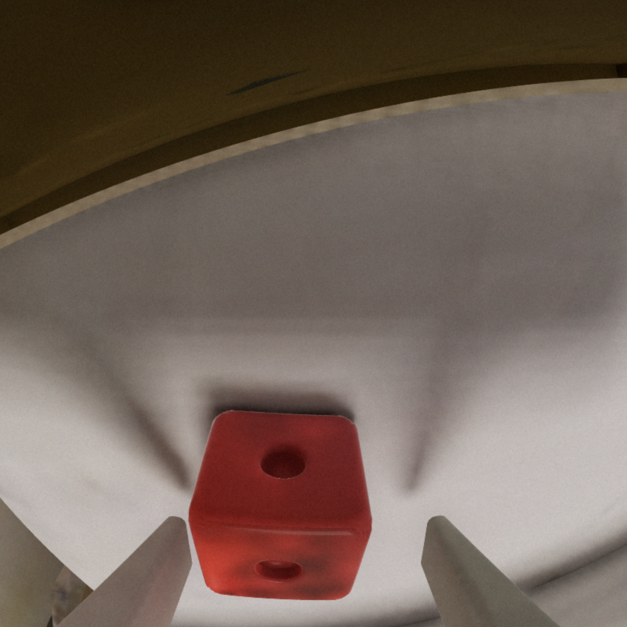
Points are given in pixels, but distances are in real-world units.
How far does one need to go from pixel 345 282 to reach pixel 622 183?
6.9cm

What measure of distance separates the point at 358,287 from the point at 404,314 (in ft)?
0.039

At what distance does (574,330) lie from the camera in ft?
0.275

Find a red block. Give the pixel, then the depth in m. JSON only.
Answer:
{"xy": [256, 470], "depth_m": 0.071}

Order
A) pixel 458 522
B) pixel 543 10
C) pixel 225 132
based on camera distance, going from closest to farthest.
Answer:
pixel 543 10 → pixel 458 522 → pixel 225 132

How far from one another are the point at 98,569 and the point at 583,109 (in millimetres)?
225

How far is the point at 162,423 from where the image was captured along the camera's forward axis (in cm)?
9.2

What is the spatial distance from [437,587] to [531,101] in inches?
4.07

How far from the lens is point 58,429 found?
94 mm

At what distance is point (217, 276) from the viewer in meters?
0.076

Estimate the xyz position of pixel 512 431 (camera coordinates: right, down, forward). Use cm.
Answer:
(5.4, 3.3, 9.7)

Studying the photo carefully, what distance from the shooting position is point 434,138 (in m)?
0.066

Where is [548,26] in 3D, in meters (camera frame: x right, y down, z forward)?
(0.052, -0.062, 0.060)

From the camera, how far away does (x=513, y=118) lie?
0.209ft

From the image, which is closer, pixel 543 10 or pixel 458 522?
pixel 543 10

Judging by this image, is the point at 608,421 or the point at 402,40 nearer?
the point at 402,40

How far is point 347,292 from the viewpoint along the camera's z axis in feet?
0.257

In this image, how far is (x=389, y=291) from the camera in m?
0.078
